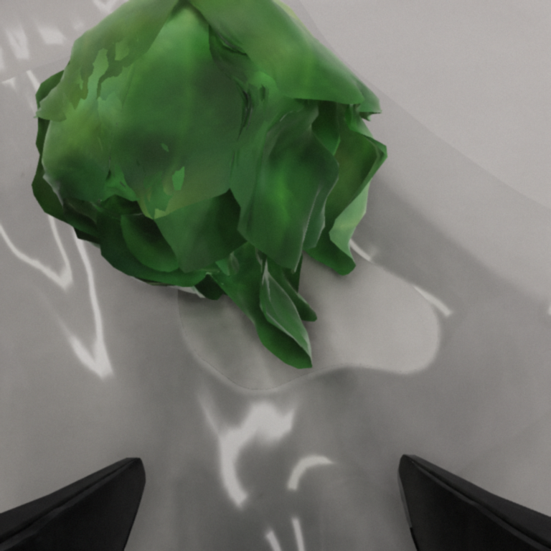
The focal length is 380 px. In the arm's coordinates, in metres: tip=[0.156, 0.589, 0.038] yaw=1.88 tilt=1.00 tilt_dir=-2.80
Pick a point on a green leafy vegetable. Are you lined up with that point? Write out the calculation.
Green leafy vegetable: at (180, 136)
Spot straight below the gripper: (275, 454)
Gap right in the picture ~ -0.023 m
Gap up in the picture ~ 0.078 m
Picture right, in the arm's axes = (cos(yaw), sin(yaw)) = (cos(1.88), sin(1.88)) = (-0.304, 0.953)
Picture up, in the arm's axes = (-sin(yaw), cos(yaw)) = (-0.953, -0.304)
Move = gap right * picture right + gap up * picture up = -0.023 * (-0.304, 0.953) + 0.078 * (-0.953, -0.304) = (-0.067, -0.046) m
Goal = tip + move = (0.156, 0.589) + (-0.067, -0.046) = (0.089, 0.543) m
Distance to move = sqrt((-0.067)**2 + (-0.046)**2) = 0.081 m
Lined up (within 0.02 m)? 0.081 >= 0.02, so no
